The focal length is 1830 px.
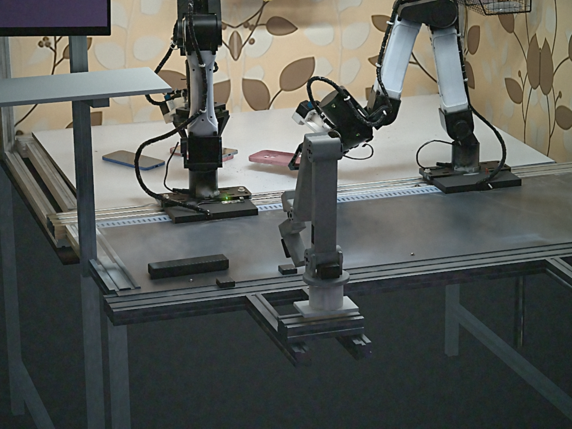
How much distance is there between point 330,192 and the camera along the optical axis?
312.1 centimetres

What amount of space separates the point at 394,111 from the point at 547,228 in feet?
1.533

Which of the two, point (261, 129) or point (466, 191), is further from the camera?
point (261, 129)

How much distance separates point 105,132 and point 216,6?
0.825 meters

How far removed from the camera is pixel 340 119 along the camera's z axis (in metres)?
3.989

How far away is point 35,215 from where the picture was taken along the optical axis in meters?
4.117

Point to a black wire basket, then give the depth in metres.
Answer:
(530, 5), 4.322 metres

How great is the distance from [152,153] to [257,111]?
1.496 ft

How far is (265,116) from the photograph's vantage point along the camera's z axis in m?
4.633

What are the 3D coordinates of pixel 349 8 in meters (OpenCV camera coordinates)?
(0.165, -0.533, 4.736)

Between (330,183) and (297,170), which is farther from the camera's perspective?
(297,170)

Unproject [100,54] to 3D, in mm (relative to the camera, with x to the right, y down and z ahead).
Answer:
(-462, -400, 4562)

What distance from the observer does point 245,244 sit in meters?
3.662

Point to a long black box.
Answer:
(218, 263)

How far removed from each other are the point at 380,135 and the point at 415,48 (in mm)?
459

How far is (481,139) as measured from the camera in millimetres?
4401

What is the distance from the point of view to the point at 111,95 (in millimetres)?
3289

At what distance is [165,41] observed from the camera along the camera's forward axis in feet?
15.108

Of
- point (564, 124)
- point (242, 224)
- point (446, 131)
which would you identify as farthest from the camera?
point (564, 124)
